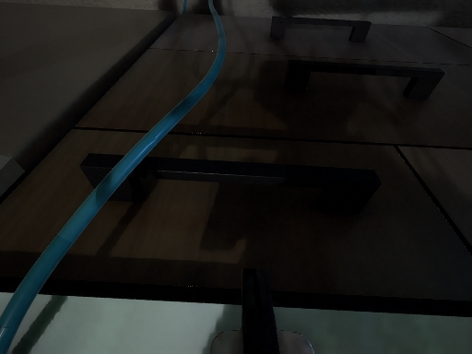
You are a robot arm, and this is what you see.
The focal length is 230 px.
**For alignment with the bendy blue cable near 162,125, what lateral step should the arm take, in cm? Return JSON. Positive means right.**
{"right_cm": -5.5}

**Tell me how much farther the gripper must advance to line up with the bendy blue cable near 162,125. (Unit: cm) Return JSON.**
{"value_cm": 6.7}

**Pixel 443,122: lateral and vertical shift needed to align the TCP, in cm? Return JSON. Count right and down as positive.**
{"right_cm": 26.8, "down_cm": -1.9}

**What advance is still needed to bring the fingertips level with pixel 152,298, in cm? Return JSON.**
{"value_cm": 2.7}

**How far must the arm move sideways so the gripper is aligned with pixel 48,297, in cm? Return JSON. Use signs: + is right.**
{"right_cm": -11.5}

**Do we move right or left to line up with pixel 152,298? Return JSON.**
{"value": "left"}

